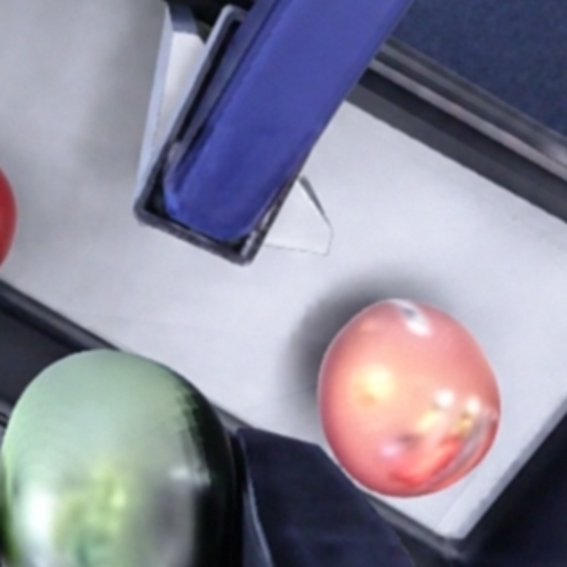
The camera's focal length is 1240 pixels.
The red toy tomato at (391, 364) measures 43mm across.
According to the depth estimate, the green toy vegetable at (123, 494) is 153mm from the camera.
